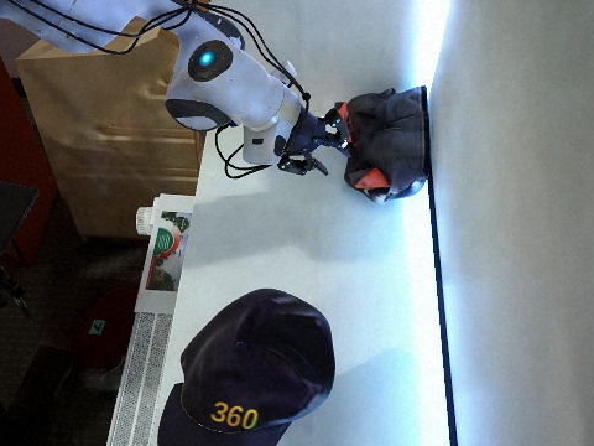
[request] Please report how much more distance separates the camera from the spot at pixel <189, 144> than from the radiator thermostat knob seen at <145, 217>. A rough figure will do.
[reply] The spot at pixel <189, 144> sits 0.3m further back.
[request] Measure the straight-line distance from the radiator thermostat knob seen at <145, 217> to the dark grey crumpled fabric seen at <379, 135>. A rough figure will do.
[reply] Around 0.5m.
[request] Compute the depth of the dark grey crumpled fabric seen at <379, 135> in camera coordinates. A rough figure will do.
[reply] The dark grey crumpled fabric seen at <379, 135> sits about 1.4m away.
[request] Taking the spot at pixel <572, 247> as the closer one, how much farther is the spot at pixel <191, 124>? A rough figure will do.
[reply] The spot at pixel <191, 124> is 0.6m farther back.
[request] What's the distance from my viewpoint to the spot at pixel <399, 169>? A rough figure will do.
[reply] Roughly 1.3m from the viewpoint.
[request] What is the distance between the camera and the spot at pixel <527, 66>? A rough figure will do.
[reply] That's 0.7m.
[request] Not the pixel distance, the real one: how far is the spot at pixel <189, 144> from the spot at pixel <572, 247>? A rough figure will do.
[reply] The distance is about 1.4m.
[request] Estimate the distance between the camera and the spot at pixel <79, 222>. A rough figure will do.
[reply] Approximately 2.2m.
